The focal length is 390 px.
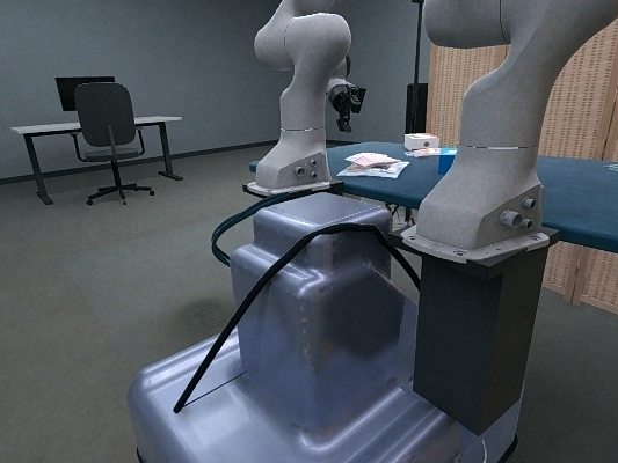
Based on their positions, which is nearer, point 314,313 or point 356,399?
point 314,313

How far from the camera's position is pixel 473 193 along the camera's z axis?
55.4 centimetres

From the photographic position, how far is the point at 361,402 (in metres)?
0.762

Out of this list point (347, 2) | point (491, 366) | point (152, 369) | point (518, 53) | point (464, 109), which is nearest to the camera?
point (518, 53)

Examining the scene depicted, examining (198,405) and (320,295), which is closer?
(320,295)

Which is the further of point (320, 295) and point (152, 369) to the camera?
point (152, 369)

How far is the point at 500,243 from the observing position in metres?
0.567

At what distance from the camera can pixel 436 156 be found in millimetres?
1379

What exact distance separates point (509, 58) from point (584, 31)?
0.081 m

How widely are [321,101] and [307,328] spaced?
557 mm

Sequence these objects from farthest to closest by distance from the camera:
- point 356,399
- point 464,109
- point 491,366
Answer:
1. point 356,399
2. point 491,366
3. point 464,109

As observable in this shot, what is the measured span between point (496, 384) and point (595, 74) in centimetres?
148.3

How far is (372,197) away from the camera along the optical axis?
0.989m

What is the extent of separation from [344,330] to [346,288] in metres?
0.081

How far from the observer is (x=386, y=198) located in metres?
0.956

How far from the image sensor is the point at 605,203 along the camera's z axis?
2.637 ft

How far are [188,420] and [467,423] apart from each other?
1.701 feet

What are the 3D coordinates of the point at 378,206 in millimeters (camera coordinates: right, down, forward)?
(131, -47, 736)

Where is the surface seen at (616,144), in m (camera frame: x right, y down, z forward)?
(1.188, -0.339, 1.545)

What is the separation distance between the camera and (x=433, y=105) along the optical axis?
2.309 m

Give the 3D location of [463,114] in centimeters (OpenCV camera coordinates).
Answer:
(23.2, -17.7, 59.3)

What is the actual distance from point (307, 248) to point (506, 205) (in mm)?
298

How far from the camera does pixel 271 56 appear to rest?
91.6 centimetres
